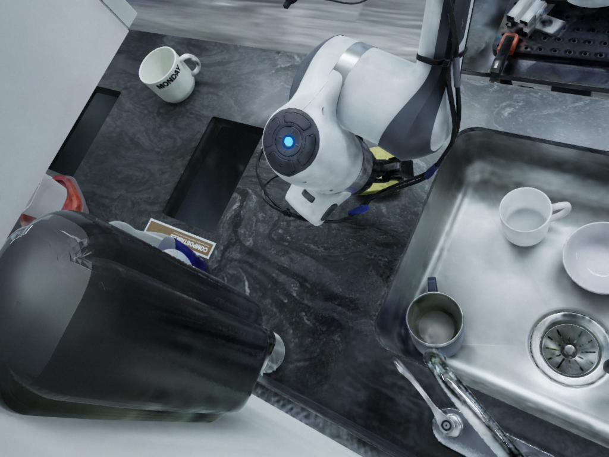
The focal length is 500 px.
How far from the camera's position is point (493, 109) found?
0.82 meters

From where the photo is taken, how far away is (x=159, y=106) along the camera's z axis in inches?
44.83

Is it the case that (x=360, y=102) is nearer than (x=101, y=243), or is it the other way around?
(x=101, y=243)

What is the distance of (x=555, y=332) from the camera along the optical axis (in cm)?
81.9

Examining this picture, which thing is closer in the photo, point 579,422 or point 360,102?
point 360,102

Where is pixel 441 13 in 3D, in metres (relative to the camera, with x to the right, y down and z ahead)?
(0.126, -0.197, 0.455)

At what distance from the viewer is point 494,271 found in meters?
0.88

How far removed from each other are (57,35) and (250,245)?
0.52 m

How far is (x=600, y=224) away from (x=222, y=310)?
670 mm

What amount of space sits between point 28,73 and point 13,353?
0.917ft

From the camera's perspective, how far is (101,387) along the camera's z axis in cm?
29.0

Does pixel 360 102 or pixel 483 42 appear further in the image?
pixel 483 42

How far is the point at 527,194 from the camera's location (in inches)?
32.70

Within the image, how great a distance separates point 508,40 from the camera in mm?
949

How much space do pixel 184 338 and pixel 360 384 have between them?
1.528ft

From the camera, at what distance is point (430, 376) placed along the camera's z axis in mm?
713

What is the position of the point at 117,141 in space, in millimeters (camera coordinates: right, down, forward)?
(-434, -202, 1151)

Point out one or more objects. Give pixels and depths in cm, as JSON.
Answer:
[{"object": "faucet handle", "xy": [445, 426], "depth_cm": 62.4}, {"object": "blue mug", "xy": [446, 323], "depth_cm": 83.7}, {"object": "white mug", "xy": [520, 214], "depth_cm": 88.7}, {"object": "sink basket strainer", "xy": [578, 352], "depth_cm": 80.6}]
